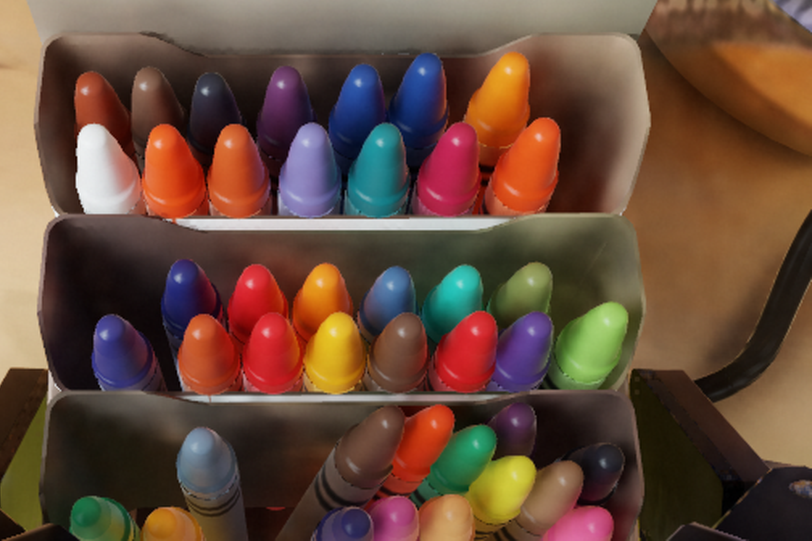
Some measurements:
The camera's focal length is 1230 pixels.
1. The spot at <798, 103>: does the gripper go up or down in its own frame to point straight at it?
It's up in the gripper's frame.
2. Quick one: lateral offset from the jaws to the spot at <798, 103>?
Roughly 9.4cm right.
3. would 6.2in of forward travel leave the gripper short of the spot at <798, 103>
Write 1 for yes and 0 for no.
0
